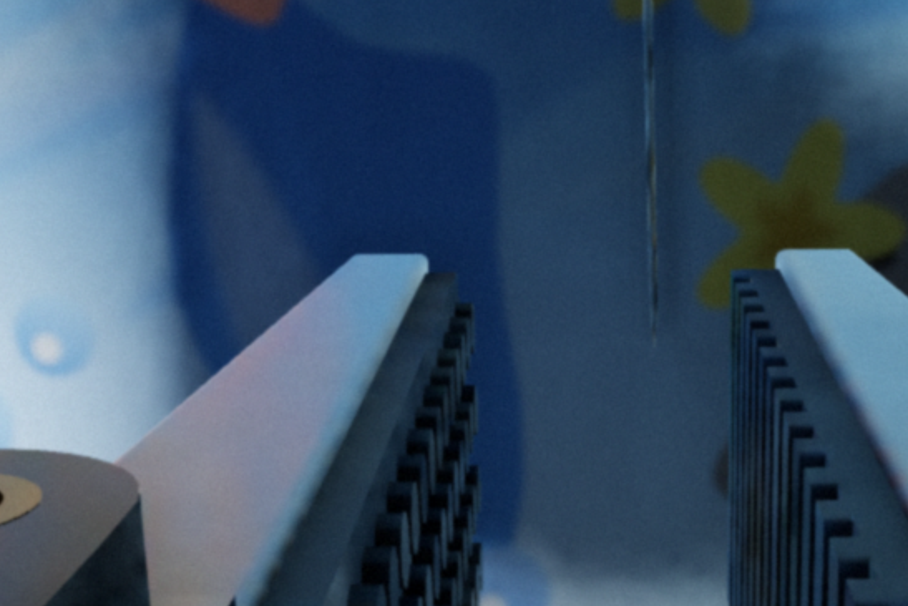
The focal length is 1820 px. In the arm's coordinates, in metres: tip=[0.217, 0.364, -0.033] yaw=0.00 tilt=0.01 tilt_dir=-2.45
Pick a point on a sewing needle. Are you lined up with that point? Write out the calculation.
Sewing needle: pixel (644, 5)
Going straight down, the gripper lands at: (609, 253)
Offset right in the picture ≈ 0.003 m
Offset up in the picture ≈ 0.024 m
Picture right, in the arm's axes = (cos(yaw), sin(yaw)) = (cos(0.00), sin(0.00)) = (1.000, 0.000)
Picture up, in the arm's axes = (-sin(yaw), cos(yaw)) = (0.000, 1.000)
Move = offset right · picture right + offset up · picture up = 0.003 · (1.000, 0.000) + 0.024 · (0.000, 1.000) = (0.003, 0.024) m
New position = tip + move = (0.217, 0.364) + (0.003, 0.024) = (0.220, 0.388) m
Distance to move = √(0.003² + 0.024²) = 0.024 m
Lined up (within 0.02 m)? 0.024 ≥ 0.02, so no
